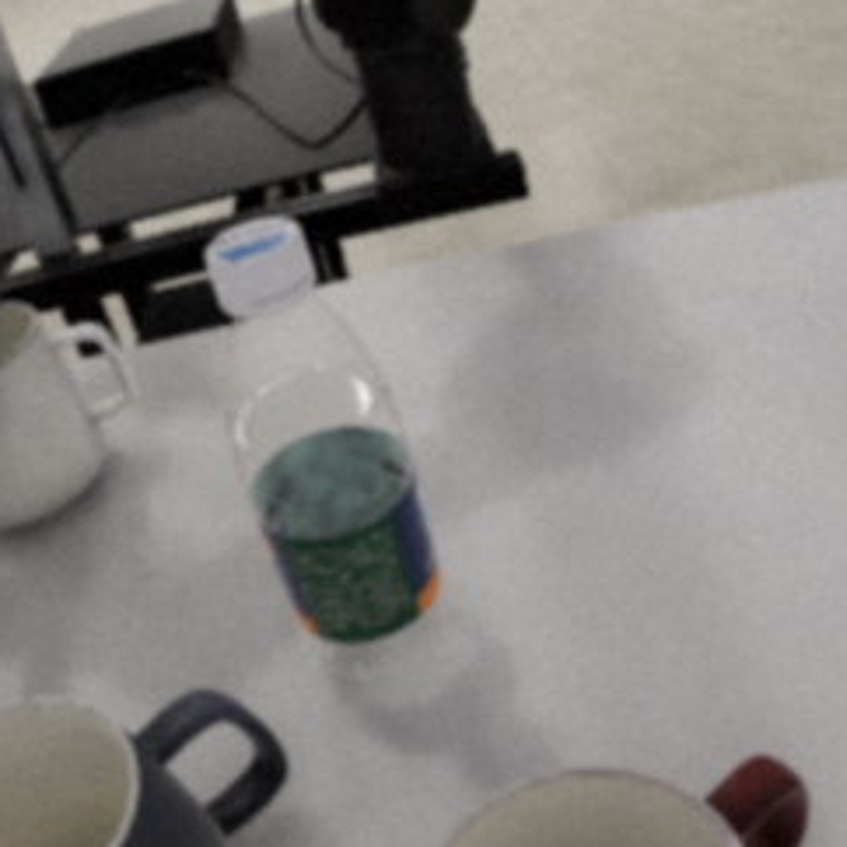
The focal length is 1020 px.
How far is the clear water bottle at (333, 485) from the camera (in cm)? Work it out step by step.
Physical size ~ 5.6 cm
Opposite edges: (252, 510), (412, 462)
Apparent size = sqrt((412 - 252)**2 + (510 - 462)**2) = 167 px
Distance from the camera = focal length * physical size / apparent size = 1020 * 5.6 / 167 = 34.2 cm
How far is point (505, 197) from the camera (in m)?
0.755
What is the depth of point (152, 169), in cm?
92.1
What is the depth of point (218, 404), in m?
0.568
